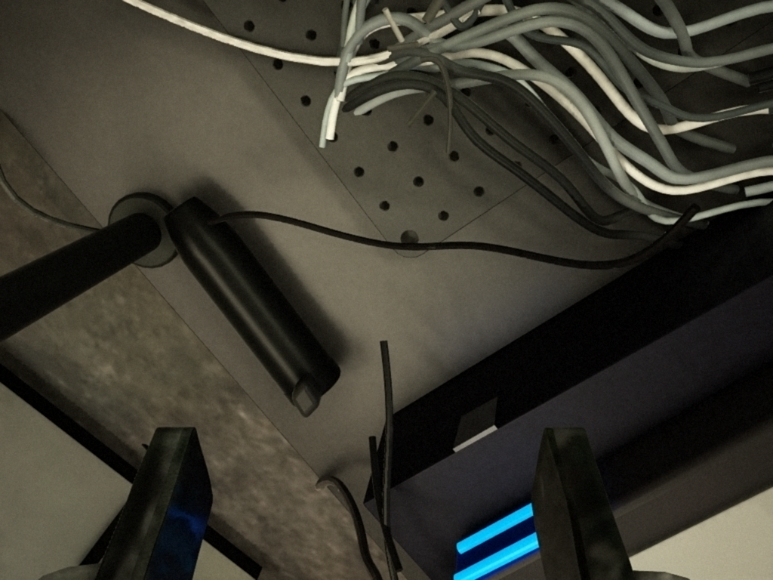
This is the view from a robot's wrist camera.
How far left or right should I steer the arm to line up with the point at x=518, y=494? Use a full sentence.
The left/right displacement of the point at x=518, y=494 relative to the tool tip is 7.7 cm to the right.

Which way must you shift to be aligned with the black cylinder located at x=277, y=320: left or right? Use a full sentence.
To line up with the black cylinder located at x=277, y=320, the gripper must shift left.

How far does the hand need to go straight ahead to be even with the black cylinder located at x=277, y=320? Use a full sentence.
In the pointing direction, the distance still to close between the jaws and the black cylinder located at x=277, y=320 is 24.4 cm.

If I wanted my jaws lined up with the point at x=539, y=445, how far would I slide sideways? Use a full sentence.
The left/right displacement of the point at x=539, y=445 relative to the tool tip is 8.6 cm to the right.

Measure how far the point at x=706, y=218 is from the gripper's fingertips. Use a full sentence.
The straight-line distance between the gripper tips and the point at x=706, y=218 is 33.3 cm.

